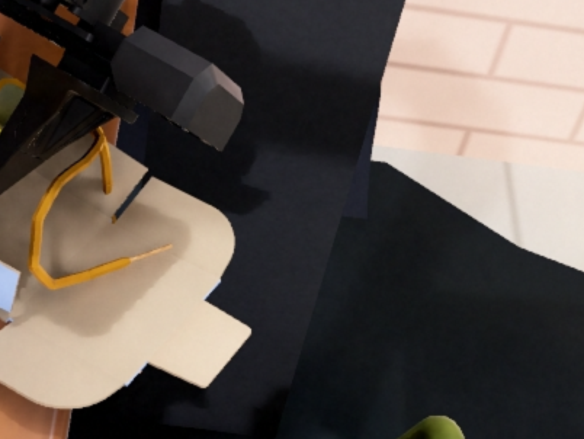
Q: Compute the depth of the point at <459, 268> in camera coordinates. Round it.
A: 124 cm
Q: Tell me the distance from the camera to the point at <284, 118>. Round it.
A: 78 cm
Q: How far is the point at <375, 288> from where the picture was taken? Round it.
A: 121 cm
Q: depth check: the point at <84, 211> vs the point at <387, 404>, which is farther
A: the point at <387, 404>
